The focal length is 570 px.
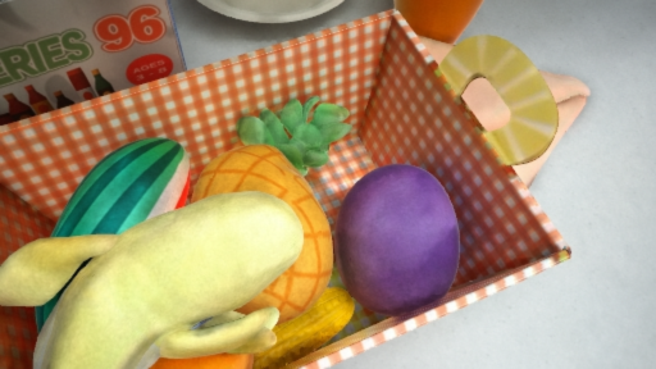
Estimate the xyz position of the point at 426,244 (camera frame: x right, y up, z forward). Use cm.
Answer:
(5.2, -3.1, 30.1)

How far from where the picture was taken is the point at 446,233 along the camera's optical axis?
1.008ft

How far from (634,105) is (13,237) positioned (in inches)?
17.67

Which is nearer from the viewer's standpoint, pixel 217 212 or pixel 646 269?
pixel 217 212

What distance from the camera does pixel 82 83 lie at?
1.039 feet

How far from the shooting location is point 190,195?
393 mm

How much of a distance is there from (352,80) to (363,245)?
0.403 feet

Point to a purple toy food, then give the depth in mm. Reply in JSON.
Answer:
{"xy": [400, 267], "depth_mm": 300}

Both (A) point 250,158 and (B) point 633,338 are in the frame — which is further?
(B) point 633,338

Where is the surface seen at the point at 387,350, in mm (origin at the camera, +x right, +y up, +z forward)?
(37, -103, 353)

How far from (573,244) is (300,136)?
0.671 feet

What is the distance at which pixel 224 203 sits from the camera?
239 millimetres

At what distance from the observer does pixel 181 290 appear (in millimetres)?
222

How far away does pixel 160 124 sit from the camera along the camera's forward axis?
33.6 cm

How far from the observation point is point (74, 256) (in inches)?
8.87

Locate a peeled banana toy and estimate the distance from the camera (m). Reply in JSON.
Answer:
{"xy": [217, 246], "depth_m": 0.228}

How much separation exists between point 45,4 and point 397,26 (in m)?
0.194

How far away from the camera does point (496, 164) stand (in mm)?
308

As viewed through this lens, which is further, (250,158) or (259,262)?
(250,158)
